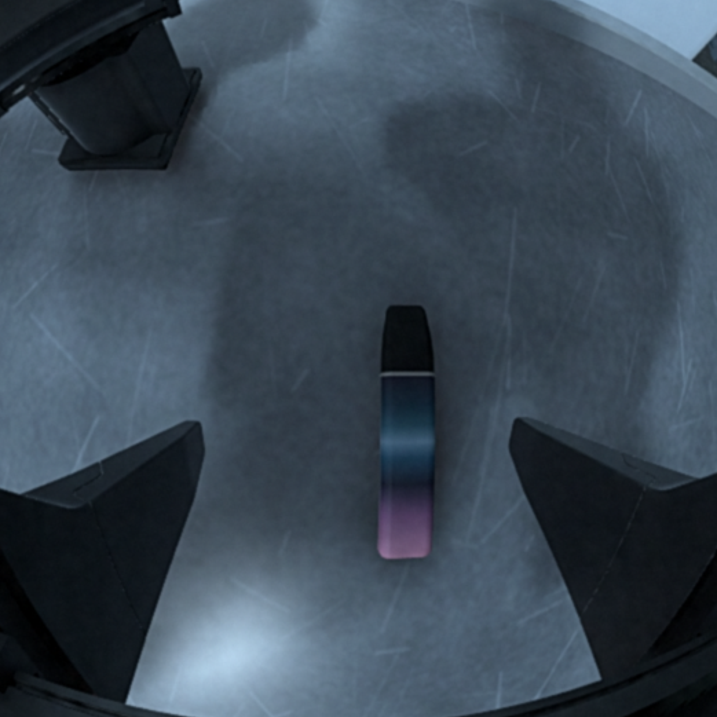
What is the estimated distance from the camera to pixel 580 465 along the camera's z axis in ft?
0.266

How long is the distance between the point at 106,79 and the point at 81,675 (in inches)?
7.21

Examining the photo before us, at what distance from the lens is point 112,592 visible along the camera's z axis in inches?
2.21

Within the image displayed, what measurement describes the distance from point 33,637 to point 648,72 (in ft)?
1.341

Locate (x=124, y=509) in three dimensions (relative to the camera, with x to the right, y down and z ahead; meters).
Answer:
(-0.041, 0.027, 0.063)

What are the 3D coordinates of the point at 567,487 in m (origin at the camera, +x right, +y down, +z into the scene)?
(0.048, 0.029, 0.085)

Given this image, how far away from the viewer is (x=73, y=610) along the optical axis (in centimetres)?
4.5

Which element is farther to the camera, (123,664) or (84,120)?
(84,120)

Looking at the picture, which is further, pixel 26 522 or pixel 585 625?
pixel 585 625

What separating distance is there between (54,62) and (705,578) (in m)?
0.229

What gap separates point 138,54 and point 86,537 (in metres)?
0.163

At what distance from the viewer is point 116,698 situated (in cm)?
5.0

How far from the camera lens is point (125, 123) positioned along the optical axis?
141 millimetres

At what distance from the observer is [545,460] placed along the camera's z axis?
0.307ft

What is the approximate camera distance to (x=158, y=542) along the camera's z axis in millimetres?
75

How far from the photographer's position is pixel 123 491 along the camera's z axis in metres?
0.063

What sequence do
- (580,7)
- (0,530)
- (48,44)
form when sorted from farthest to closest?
(580,7)
(48,44)
(0,530)

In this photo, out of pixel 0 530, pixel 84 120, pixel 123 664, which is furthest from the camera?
pixel 84 120

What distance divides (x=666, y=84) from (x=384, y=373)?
0.322 meters

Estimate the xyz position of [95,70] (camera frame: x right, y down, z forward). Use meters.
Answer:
(-0.093, -0.109, 0.107)

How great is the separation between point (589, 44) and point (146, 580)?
36.9cm

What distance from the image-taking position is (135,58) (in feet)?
0.371

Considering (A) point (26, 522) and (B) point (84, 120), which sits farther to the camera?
(B) point (84, 120)
